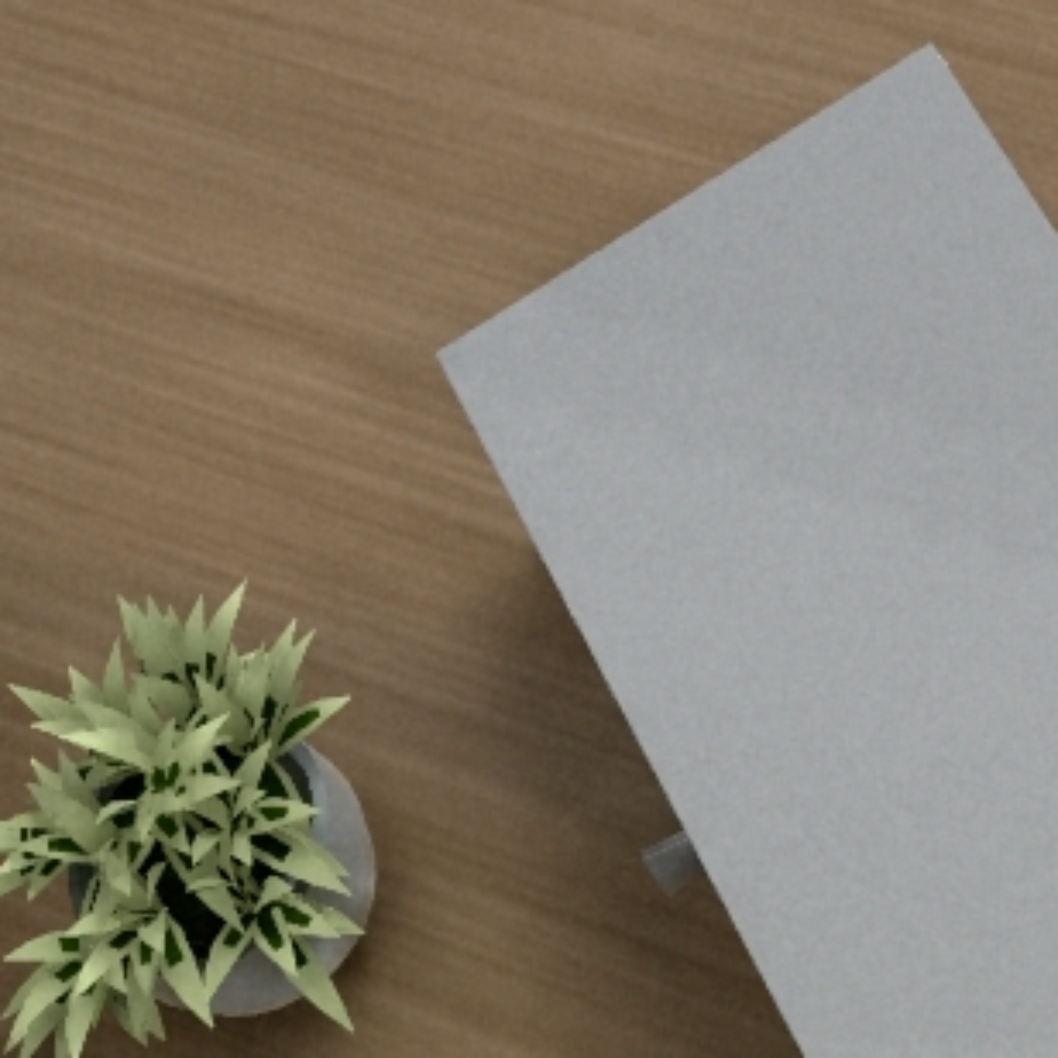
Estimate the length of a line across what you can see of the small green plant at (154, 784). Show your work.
Physical size ≈ 9.1 cm
Edges: (137, 608), (177, 1005)
Size in the image = √((177 − 137)² + (1005 − 608)²) = 399 px
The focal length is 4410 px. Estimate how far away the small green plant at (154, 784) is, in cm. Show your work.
Distance from the camera = focal length × physical size ÷ size in the image = 4410 × 9.1 ÷ 399 = 100.6 cm
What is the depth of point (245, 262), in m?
1.149
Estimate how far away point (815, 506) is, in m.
0.962
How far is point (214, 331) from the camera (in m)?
1.141
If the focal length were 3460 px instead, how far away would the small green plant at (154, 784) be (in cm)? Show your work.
Distance from the camera = focal length × physical size ÷ size in the image = 3460 × 9.1 ÷ 399 = 78.9 cm
